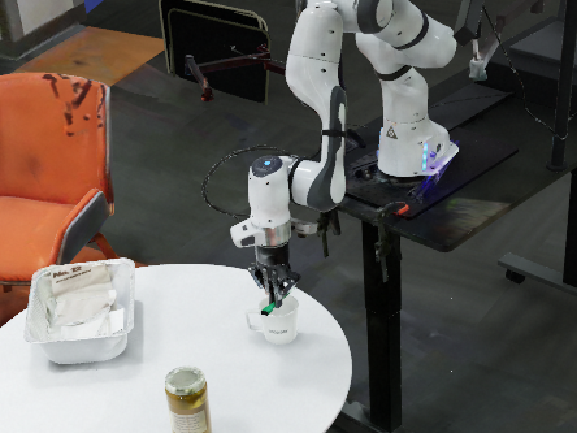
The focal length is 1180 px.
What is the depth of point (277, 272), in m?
2.62
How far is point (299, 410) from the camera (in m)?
2.56
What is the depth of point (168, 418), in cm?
258.9
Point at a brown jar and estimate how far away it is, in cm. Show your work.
Location: (181, 407)
Edges: (169, 419), (210, 412)
Size in pixels = √((210 − 169)² + (419 − 412)²) = 42 px
Actual size ≈ 8.7 cm
Distance = focal length × actual size ÷ size in pixels = 1180 × 8.7 ÷ 42 = 244.4 cm
